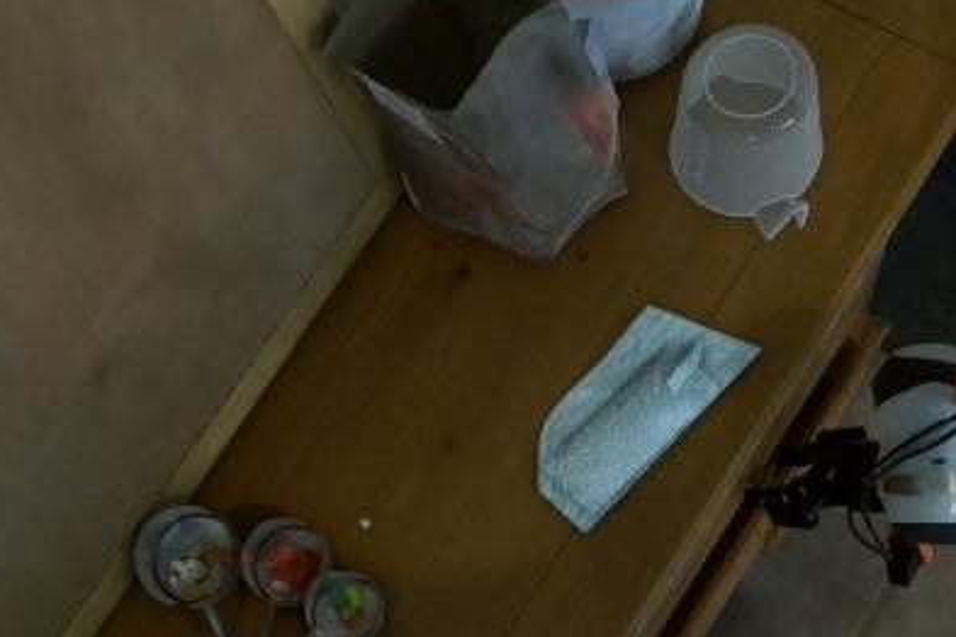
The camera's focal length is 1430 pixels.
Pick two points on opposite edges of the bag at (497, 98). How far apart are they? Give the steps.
Physical size: about 18.9 cm
Endpoints: (399, 158), (598, 38)
Apparent size = sqrt((598 - 399)^2 + (158 - 38)^2) = 232 px
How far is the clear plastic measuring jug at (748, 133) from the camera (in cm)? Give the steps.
Physical size: about 16.2 cm
Endpoints: (733, 216), (769, 27)
Apparent size = sqrt((769 - 733)^2 + (216 - 27)^2) = 192 px
Distance = focal length * physical size / apparent size = 1430 * 16.2 / 192 = 120.7 cm
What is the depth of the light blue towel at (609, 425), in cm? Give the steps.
Physical size: about 19.7 cm
Endpoints: (544, 493), (705, 327)
Apparent size = sqrt((705 - 544)^2 + (493 - 327)^2) = 231 px
Distance = focal length * physical size / apparent size = 1430 * 19.7 / 231 = 122.0 cm
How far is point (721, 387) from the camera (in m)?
1.197
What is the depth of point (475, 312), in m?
1.252
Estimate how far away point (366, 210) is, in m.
1.252
